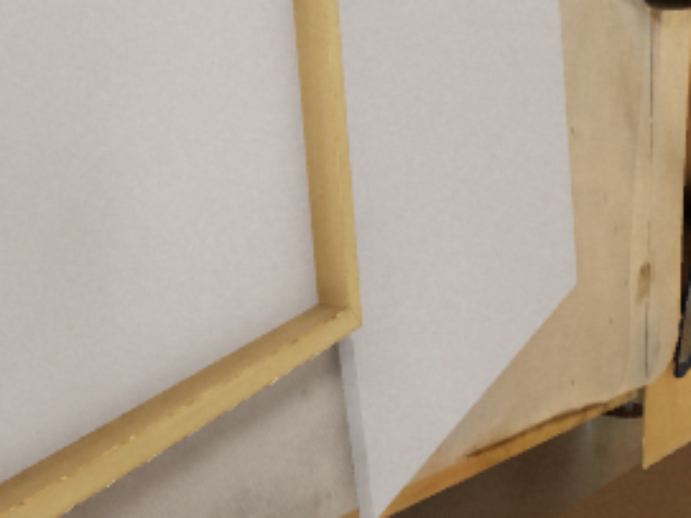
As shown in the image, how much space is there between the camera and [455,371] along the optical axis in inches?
15.18

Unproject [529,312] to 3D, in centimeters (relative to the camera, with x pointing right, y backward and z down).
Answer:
(5.8, -43.7, 1.7)

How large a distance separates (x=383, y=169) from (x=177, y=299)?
0.115 metres

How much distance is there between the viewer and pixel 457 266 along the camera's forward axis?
383mm

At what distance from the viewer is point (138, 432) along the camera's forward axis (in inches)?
8.41

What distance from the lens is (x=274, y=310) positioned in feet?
0.861

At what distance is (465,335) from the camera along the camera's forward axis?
0.391 meters

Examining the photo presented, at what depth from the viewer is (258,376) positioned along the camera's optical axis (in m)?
0.245

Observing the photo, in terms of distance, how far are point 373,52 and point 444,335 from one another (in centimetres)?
8.8

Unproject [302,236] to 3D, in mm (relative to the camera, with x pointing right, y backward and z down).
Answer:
(-9, -271, -5)

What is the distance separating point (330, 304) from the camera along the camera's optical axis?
27.7cm

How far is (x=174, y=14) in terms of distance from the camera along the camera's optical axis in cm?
22.9

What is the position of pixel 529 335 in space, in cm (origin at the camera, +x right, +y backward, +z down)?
(5.8, -43.8, 2.4)

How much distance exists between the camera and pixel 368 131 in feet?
1.080
